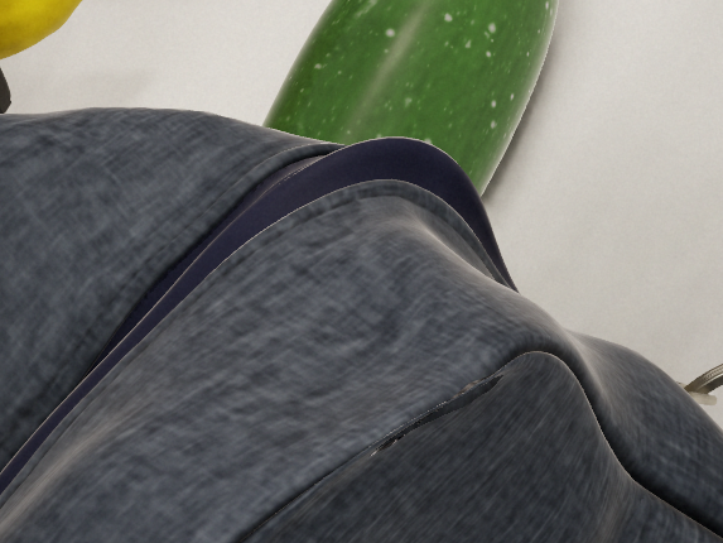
1. distance from camera to the spot at <164, 224>?
44.2 cm
2. Straight-line distance, the spot at <56, 229> to the spot at <110, 224>?
0.7 cm
3. Quick one: depth of the spot at <56, 229>?
44.4 cm
4. Which is nearer to the camera, would you say: the spot at <512, 263> or the spot at <613, 461>?
the spot at <613, 461>
